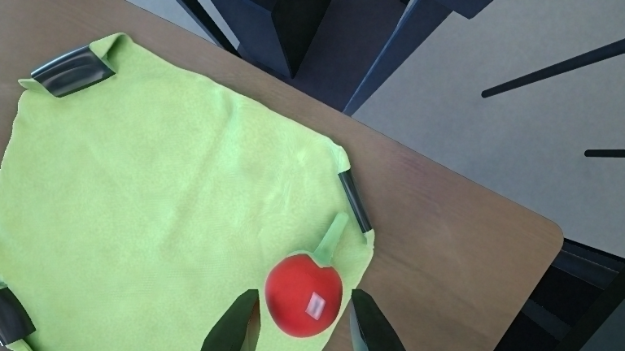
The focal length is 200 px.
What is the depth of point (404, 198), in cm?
16.1
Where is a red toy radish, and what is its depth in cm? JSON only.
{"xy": [292, 305], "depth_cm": 11.5}
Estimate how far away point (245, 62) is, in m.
0.151
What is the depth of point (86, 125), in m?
0.157
